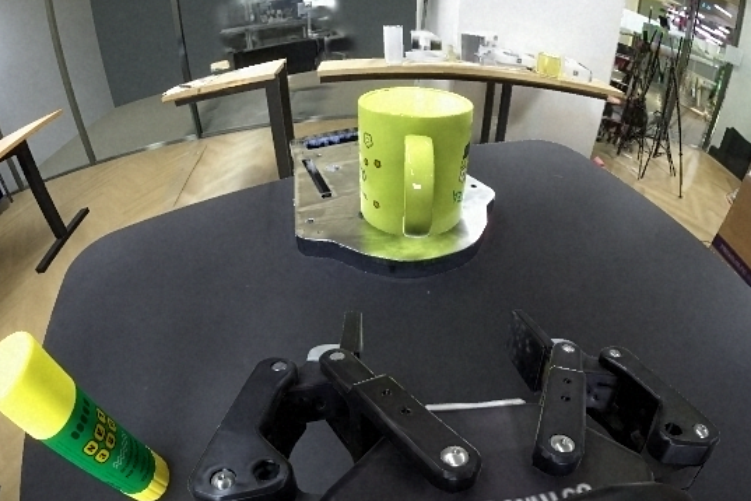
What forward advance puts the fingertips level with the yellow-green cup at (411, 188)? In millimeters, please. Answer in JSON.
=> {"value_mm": 62}
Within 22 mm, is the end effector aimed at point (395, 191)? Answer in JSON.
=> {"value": false}
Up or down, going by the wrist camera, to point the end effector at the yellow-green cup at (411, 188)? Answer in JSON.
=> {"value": "up"}
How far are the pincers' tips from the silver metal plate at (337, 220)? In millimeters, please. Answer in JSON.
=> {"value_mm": 155}
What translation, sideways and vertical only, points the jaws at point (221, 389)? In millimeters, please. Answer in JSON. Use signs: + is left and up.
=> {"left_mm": 121, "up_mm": -53}
